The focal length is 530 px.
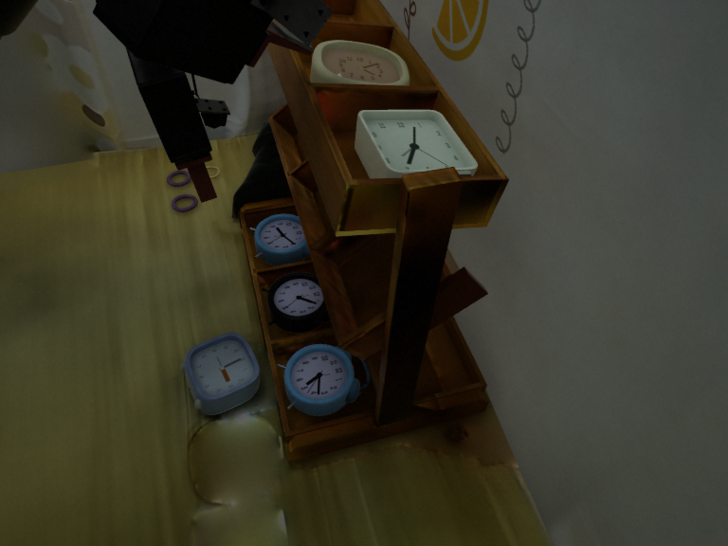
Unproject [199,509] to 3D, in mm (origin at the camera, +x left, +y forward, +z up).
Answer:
(185, 601, -266)

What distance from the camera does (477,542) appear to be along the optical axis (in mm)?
589

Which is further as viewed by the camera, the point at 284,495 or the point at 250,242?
the point at 250,242

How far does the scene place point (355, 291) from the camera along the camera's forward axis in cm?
58.4

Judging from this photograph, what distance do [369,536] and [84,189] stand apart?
75.3 cm

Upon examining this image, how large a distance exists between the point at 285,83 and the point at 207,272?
40.3cm

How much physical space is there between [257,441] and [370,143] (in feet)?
1.340

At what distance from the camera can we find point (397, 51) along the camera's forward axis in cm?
55.7

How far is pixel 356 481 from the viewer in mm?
628

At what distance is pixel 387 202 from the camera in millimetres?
384

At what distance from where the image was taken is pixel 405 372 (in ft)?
1.793

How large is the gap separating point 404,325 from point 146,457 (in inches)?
14.83

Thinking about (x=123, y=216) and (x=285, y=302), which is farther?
(x=123, y=216)

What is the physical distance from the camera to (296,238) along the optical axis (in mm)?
829

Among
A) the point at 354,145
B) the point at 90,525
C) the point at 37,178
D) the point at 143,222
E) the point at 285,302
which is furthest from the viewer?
the point at 37,178

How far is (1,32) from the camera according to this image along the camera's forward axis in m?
0.525

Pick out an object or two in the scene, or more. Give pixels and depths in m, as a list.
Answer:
- light blue square alarm clock (209, 363): 0.688 m
- light blue round alarm clock (324, 374): 0.674 m

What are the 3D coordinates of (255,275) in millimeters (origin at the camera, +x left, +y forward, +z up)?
(158, 777, -3)
